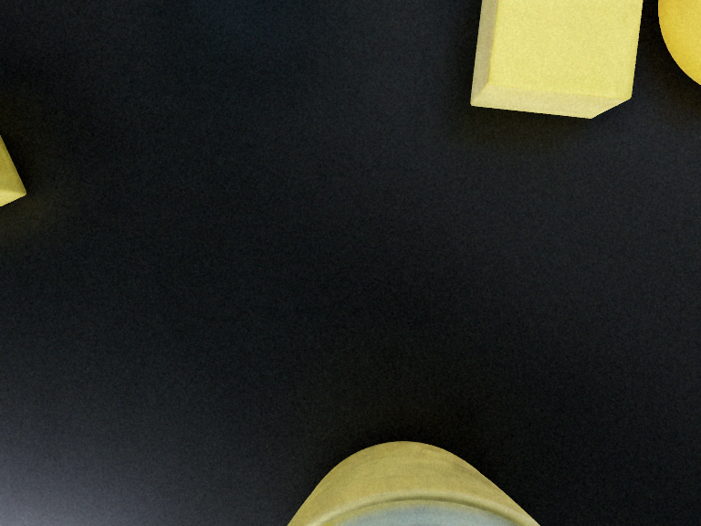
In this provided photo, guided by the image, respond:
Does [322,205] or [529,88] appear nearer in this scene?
[529,88]

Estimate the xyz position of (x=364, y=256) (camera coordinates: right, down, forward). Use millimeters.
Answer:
(4, -2, 235)

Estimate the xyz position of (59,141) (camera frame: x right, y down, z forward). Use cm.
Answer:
(-8.1, -3.4, 23.6)

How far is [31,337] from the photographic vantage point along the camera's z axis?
23.8 centimetres

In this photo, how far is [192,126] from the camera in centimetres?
23.5

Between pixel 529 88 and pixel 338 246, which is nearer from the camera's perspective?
pixel 529 88

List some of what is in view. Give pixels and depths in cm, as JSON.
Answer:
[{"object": "yellow cup", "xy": [396, 477], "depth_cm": 17.0}]

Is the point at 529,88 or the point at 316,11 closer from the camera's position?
the point at 529,88

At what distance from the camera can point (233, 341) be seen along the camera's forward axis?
0.237 meters

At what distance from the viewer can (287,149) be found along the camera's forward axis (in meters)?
0.235

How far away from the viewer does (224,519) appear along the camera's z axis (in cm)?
23.8

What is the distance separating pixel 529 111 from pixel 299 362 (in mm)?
94

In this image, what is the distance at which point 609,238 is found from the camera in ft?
0.768

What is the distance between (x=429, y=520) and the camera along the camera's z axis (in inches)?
5.44

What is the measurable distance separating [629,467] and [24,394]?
0.562ft

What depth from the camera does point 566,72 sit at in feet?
0.650

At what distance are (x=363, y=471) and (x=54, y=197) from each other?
0.119 metres

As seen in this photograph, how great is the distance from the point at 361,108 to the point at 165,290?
7.5 cm
